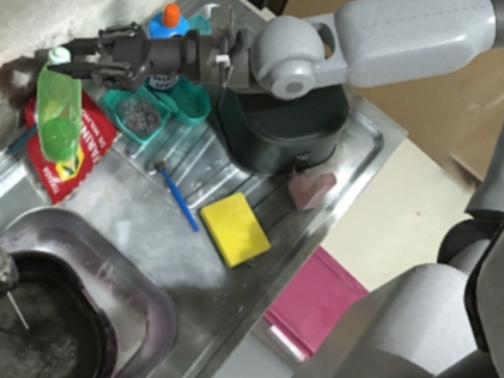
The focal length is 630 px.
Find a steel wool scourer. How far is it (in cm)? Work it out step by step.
Pixel: (128, 110)
Endpoints: (122, 98), (154, 131)
Apparent span = √((154 - 122)² + (131 - 98)²) = 46 px
Real span ≈ 8.5 cm
Distance = focal length · real span / apparent span = 630 · 8.5 / 46 = 116.4 cm
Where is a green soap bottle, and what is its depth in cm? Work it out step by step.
Pixel: (62, 107)
Endpoints: (37, 105), (81, 105)
Apparent span = 81 - 37 = 44 px
Real span ≈ 6.1 cm
Distance = focal length · real span / apparent span = 630 · 6.1 / 44 = 87.3 cm
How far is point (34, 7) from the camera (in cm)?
92.4
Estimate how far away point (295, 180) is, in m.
1.162
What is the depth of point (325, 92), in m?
1.149
